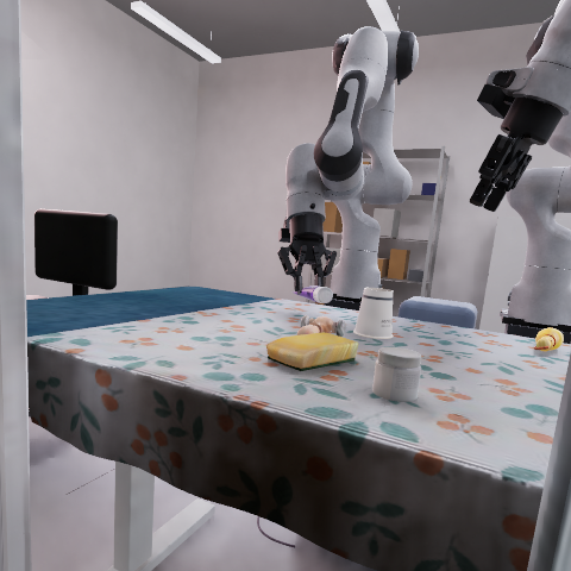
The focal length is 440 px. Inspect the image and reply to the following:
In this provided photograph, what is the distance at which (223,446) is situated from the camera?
1.457 ft

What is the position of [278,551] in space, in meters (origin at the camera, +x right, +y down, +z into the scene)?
(-0.018, 0.722, 1.139)

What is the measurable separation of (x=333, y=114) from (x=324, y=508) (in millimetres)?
789

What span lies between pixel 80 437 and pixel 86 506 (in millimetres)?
920

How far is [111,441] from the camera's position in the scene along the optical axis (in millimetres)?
524

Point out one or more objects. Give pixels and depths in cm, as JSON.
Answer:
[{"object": "small white jar", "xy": [390, 376], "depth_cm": 46.7}, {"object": "yellow sponge", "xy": [295, 352], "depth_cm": 54.9}, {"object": "white paper cup", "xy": [378, 326], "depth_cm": 78.9}, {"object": "office chair", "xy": [85, 259], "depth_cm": 170.9}]

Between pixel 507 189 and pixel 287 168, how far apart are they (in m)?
0.471

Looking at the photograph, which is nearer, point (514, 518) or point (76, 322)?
point (514, 518)

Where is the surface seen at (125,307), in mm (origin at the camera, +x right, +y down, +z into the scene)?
(-327, 46, 894)

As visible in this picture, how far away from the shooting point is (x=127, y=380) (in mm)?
494

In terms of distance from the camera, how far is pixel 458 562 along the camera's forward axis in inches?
13.71

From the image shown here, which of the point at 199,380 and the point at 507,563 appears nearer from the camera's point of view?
the point at 507,563

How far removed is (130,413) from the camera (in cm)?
50.2

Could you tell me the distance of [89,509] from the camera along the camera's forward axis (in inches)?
49.09

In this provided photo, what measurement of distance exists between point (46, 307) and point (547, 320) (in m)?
1.129

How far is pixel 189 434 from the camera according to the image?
462 mm

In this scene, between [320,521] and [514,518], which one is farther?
[320,521]

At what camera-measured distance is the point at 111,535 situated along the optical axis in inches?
45.06
